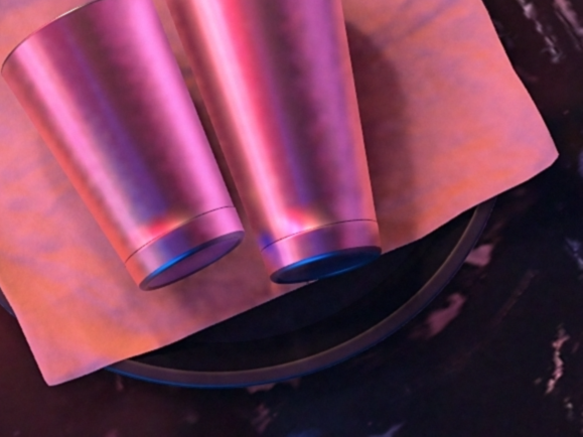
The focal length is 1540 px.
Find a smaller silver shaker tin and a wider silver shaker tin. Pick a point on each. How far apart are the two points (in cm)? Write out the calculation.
Smaller silver shaker tin: pixel (91, 57), depth ≈ 76.6 cm
Wider silver shaker tin: pixel (295, 85), depth ≈ 76.5 cm
Difference in the image plane ≈ 10.2 cm
Depth difference = 76.6 − 76.5 = 0.1 cm
Total distance = √(difference in the image plane² + depth difference²) = √(10.2² + 0.1²) = 10.2 cm
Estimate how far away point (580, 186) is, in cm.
83.2
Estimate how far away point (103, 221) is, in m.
0.771
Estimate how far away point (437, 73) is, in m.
0.851
